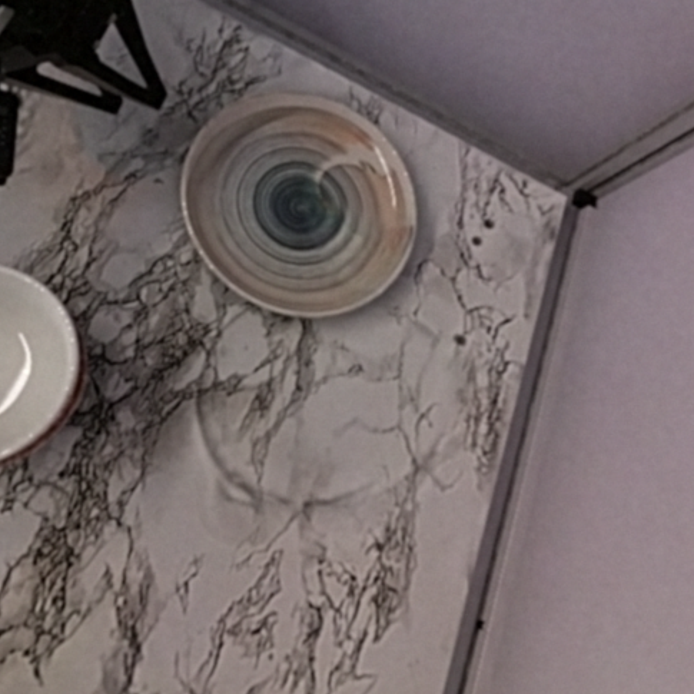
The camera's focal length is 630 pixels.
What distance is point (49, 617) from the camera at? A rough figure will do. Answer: 43 centimetres.
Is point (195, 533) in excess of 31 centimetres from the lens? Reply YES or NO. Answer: YES.
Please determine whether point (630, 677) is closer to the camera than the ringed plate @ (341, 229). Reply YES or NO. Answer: YES.
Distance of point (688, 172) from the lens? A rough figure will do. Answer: 52 centimetres.
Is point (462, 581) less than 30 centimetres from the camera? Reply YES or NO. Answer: NO.
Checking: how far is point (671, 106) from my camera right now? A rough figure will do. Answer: 53 centimetres.
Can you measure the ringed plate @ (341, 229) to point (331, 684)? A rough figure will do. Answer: 35 centimetres.
